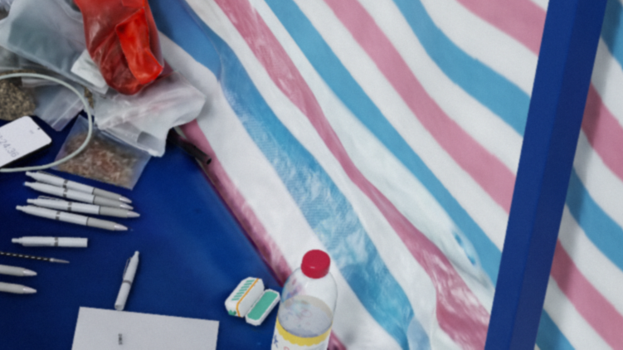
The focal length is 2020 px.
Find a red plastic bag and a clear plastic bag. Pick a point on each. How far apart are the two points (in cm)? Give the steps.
Red plastic bag: pixel (119, 21), depth ≈ 273.8 cm
Clear plastic bag: pixel (148, 126), depth ≈ 270.3 cm
Gap across the image ≈ 14.6 cm
Depth gap = 273.8 - 270.3 = 3.5 cm
Distance = sqrt(gap across the image^2 + depth gap^2) = sqrt(14.6^2 + 3.5^2) = 15.0 cm
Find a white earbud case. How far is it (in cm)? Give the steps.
Location: (239, 299)
Opposite edges: (235, 288), (267, 314)
Span in pixels = sqrt((267 - 235)^2 + (314 - 288)^2) = 41 px
Physical span ≈ 5.3 cm
Distance from the camera = focal length * physical span / span in pixels = 2020 * 5.3 / 41 = 261.1 cm
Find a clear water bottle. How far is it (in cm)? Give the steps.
Location: (300, 292)
Opposite edges: (279, 306), (333, 316)
Span in pixels = sqrt((333 - 279)^2 + (316 - 306)^2) = 55 px
Physical span ≈ 6.3 cm
Distance from the camera = focal length * physical span / span in pixels = 2020 * 6.3 / 55 = 231.4 cm
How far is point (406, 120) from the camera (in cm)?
224.2
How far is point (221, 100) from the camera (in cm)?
273.9
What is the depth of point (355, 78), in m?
2.332
